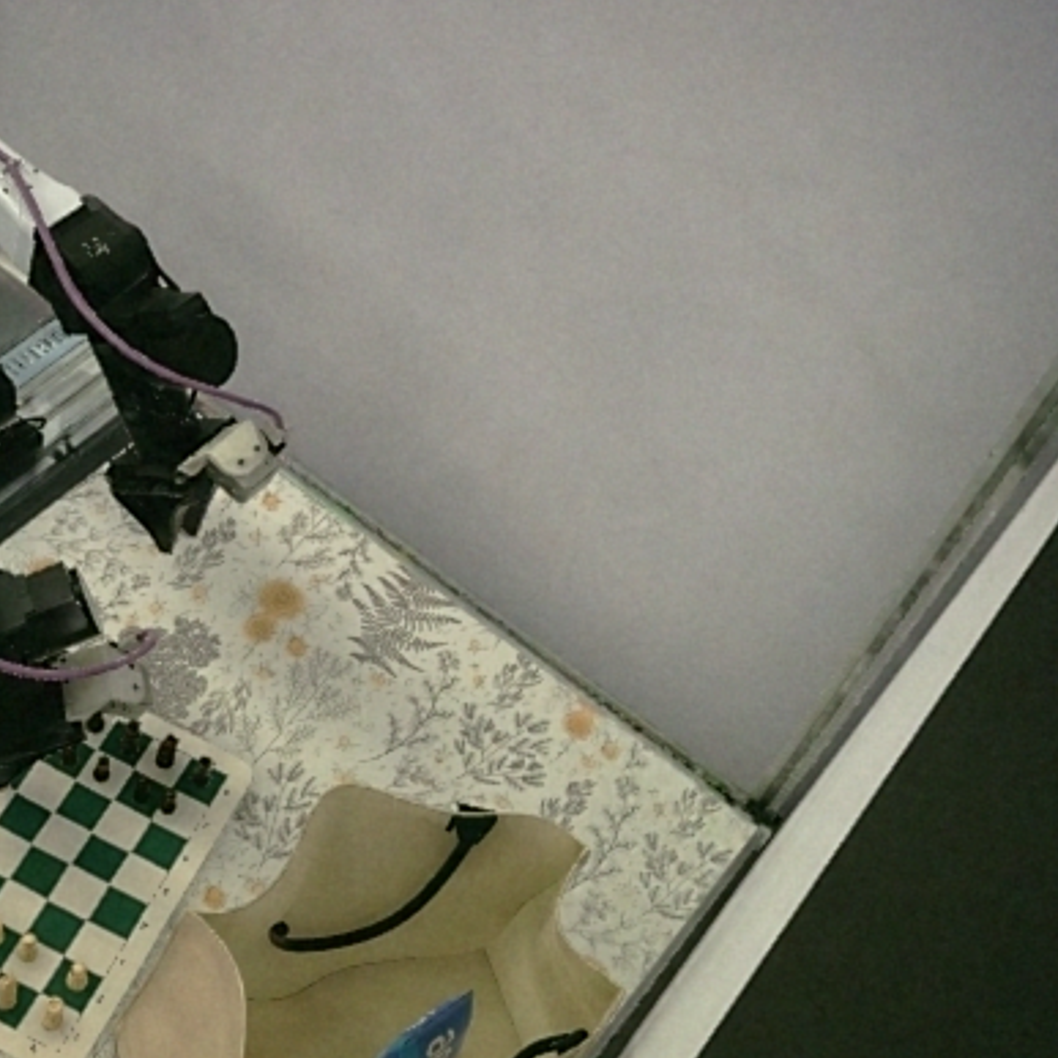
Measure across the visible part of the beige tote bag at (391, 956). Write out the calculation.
True size ≈ 35.4 cm
Edges: (112, 1024), (560, 916)
Size in the image = sqrt((560 - 112)^2 + (1024 - 916)^2) = 461 px
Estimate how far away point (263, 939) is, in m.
1.481
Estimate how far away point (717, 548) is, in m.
1.664
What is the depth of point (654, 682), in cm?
181.9
